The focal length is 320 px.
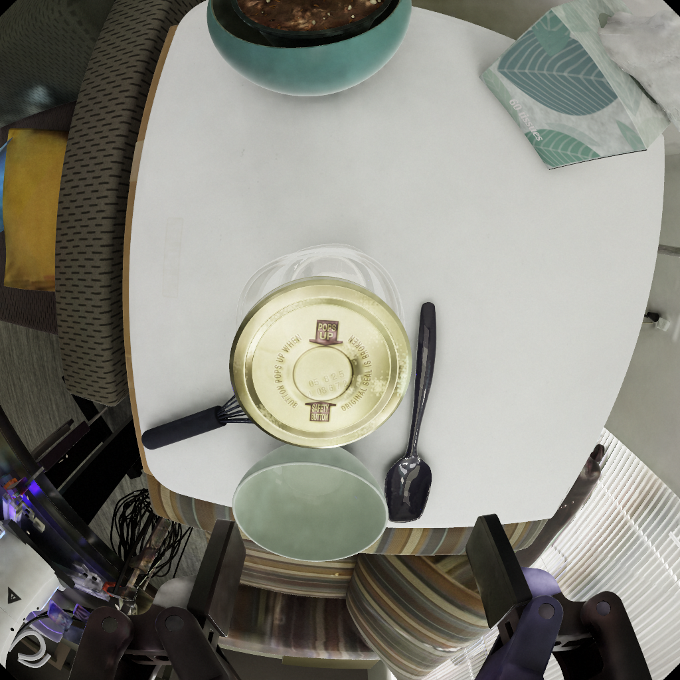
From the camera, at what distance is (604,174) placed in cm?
23.7

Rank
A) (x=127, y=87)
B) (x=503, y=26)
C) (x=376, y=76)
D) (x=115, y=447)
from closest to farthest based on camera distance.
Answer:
(x=376, y=76), (x=127, y=87), (x=503, y=26), (x=115, y=447)

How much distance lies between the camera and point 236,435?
327 millimetres

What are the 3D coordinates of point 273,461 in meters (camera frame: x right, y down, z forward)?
(-0.055, 0.102, 0.254)

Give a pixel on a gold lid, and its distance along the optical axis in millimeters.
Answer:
(328, 384), 115 millimeters

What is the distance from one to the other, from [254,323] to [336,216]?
187 millimetres

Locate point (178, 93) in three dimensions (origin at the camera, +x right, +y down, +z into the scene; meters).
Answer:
(-0.154, -0.234, 0.218)

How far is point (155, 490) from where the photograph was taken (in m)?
0.431

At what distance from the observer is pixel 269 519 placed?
314mm

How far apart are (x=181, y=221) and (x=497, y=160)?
296mm

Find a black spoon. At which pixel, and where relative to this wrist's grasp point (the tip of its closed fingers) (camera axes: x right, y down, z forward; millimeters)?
[402,480], offset (64, 93, 231)

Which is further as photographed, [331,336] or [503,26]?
[503,26]

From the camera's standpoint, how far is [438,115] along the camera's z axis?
23.0 cm

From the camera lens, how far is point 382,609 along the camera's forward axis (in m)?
0.584

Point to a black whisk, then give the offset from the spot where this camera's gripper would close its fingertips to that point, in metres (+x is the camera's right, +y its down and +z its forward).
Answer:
(187, 431), offset (-0.160, 0.025, 0.184)

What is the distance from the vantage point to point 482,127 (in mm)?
232

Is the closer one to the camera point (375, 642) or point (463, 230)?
point (463, 230)

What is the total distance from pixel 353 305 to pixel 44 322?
789 millimetres

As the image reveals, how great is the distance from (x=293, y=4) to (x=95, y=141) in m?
0.313

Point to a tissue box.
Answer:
(572,121)

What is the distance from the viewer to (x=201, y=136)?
0.234 metres

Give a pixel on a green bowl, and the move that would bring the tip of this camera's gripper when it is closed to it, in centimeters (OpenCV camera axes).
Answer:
[272,501], offset (-8.2, 11.5, 21.8)
